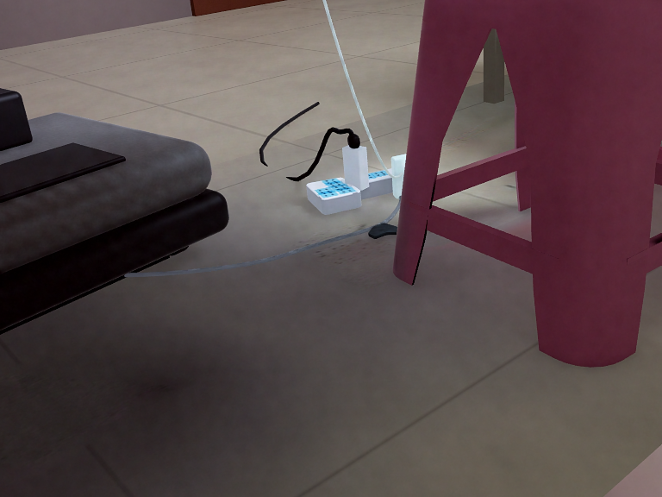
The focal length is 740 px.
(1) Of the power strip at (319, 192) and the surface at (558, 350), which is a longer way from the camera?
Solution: power strip at (319, 192)
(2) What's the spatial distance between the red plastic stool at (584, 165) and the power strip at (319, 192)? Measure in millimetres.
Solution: 627
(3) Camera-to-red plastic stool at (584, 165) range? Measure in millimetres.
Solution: 781
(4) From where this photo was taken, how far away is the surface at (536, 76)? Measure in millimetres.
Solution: 800
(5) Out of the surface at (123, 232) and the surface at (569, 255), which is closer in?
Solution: surface at (569, 255)
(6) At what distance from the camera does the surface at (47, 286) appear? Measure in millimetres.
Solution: 982
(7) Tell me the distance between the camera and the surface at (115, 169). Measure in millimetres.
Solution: 1053
